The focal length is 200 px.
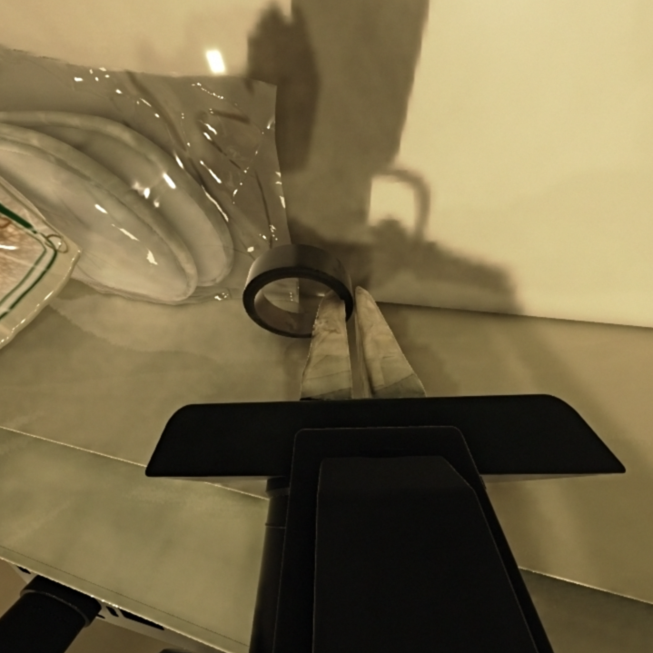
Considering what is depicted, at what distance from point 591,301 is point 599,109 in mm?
118

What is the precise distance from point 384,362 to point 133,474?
0.573 ft

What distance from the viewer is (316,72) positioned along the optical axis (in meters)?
0.084

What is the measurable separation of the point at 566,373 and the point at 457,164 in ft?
0.476

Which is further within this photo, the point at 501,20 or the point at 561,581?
the point at 561,581

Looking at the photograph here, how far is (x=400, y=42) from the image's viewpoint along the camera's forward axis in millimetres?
74

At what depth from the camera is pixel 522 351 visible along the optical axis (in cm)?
13.8

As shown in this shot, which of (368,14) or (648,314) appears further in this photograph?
(648,314)

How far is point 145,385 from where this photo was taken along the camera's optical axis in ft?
0.482

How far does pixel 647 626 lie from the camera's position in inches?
3.09

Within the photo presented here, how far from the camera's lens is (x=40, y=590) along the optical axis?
227mm

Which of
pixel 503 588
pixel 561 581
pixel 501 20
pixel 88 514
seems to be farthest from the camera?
pixel 88 514

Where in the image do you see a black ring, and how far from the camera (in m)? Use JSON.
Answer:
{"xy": [334, 269], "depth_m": 0.102}

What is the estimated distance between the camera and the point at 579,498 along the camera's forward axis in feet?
0.302

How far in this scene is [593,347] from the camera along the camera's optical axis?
0.136m

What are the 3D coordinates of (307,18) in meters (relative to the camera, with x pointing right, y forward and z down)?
(-0.006, 0.075, -0.107)

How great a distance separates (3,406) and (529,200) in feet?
1.158

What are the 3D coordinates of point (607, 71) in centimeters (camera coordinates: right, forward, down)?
(9.5, 6.9, -8.5)
